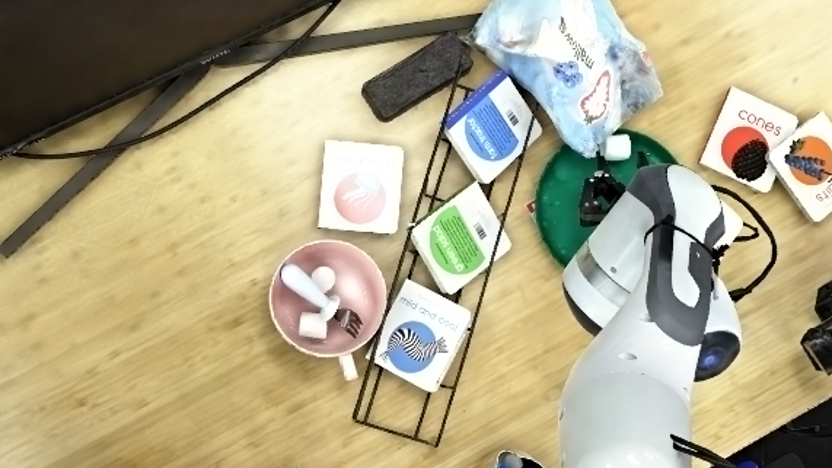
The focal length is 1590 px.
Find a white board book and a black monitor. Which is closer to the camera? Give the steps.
White board book: at (427, 318), depth ≈ 176.7 cm
Black monitor: at (72, 8), depth ≈ 148.8 cm
Compare the depths: 148.8 < 176.7
Answer: black monitor
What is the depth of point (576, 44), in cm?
176.6
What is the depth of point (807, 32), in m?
1.90
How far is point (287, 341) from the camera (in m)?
1.71
